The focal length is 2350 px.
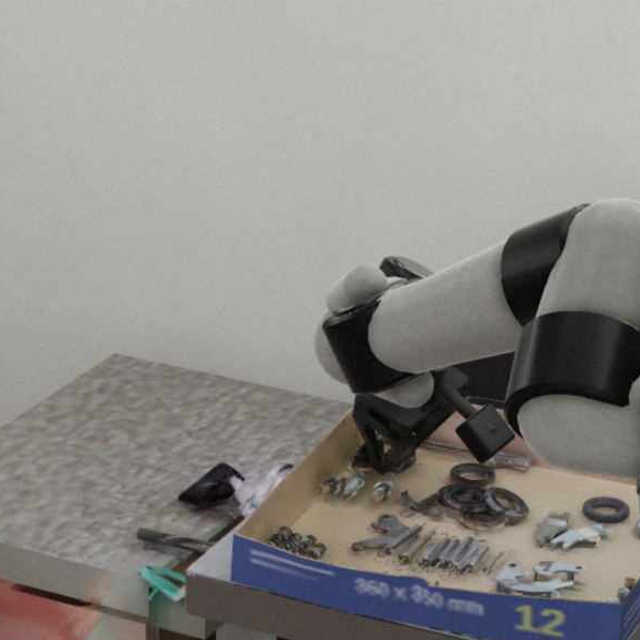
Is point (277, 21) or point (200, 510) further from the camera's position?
point (277, 21)

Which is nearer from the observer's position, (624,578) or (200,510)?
(624,578)

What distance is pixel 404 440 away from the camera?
7.312 feet

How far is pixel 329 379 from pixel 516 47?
0.513 metres

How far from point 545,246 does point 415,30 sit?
1163mm

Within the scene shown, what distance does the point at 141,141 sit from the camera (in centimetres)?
295.7

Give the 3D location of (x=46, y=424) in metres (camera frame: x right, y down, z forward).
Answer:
(-0.330, 0.126, 2.844)

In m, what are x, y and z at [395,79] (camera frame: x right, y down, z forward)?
(0.089, -0.284, 2.771)

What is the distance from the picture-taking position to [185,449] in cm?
278.5

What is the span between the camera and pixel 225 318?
9.803 ft

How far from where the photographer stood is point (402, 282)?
1.809 meters

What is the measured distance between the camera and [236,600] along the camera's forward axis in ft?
6.876

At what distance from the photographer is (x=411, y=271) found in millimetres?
2079

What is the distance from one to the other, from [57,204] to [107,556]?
0.665 m

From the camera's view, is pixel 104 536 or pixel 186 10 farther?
pixel 186 10

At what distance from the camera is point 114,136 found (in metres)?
2.972

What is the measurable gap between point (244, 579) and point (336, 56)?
0.901m
